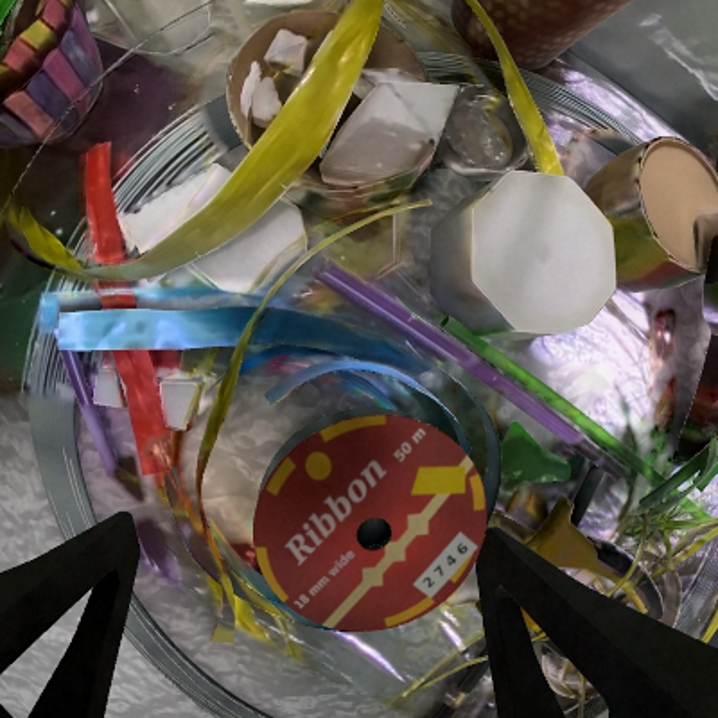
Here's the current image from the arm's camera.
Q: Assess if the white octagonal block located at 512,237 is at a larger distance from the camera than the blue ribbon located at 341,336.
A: no
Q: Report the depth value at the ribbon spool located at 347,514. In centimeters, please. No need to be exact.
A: 14
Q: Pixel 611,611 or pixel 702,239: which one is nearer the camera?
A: pixel 611,611
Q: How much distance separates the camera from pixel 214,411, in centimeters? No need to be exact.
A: 14
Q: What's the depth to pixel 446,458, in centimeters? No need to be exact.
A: 15
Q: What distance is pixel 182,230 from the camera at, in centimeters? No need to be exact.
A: 15
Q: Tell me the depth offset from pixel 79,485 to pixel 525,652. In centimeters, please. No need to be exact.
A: -8
